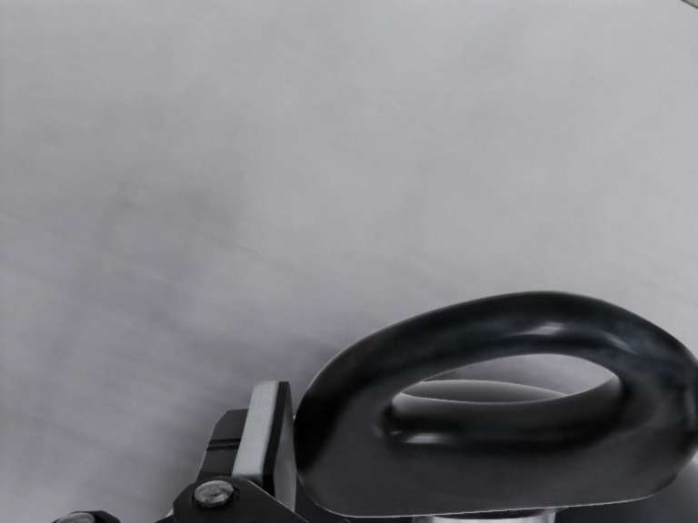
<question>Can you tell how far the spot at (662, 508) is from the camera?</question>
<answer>Approx. 0.196 m.</answer>
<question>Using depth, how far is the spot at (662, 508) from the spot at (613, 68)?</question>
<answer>Approx. 0.121 m.</answer>
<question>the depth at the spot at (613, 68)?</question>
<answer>Approx. 0.220 m.</answer>
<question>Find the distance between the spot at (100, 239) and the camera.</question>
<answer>Approx. 0.240 m.</answer>
